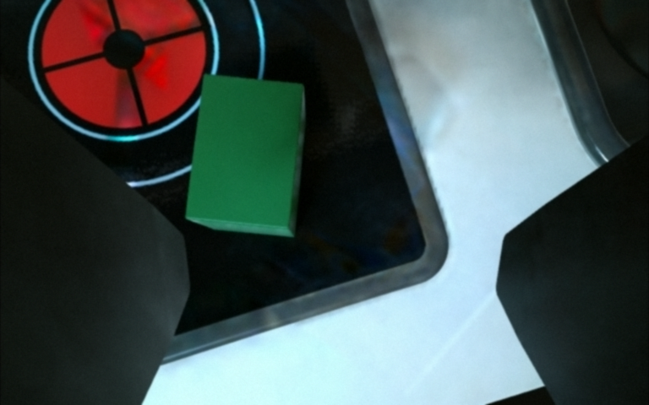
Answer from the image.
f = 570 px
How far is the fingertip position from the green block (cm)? 5.1 cm
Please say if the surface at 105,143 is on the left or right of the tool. left
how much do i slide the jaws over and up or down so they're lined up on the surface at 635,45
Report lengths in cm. right 13.0 cm / up 0.9 cm
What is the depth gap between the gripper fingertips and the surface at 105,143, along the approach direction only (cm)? 8.7 cm
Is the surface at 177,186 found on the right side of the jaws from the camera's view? no
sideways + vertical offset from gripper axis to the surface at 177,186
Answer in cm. left 5.0 cm / down 2.1 cm
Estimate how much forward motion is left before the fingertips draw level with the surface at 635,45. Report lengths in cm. 16.3 cm
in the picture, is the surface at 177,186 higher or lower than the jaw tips higher
